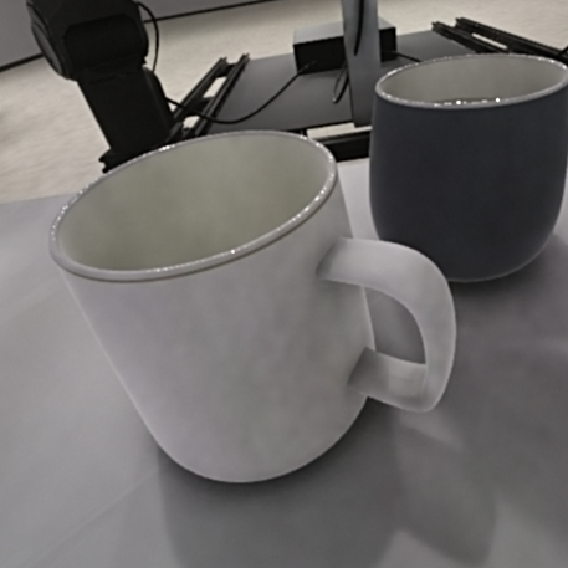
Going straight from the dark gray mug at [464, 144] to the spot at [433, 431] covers 10 cm.
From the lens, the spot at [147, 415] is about 13 cm away.
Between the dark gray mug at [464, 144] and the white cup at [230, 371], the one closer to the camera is the white cup.
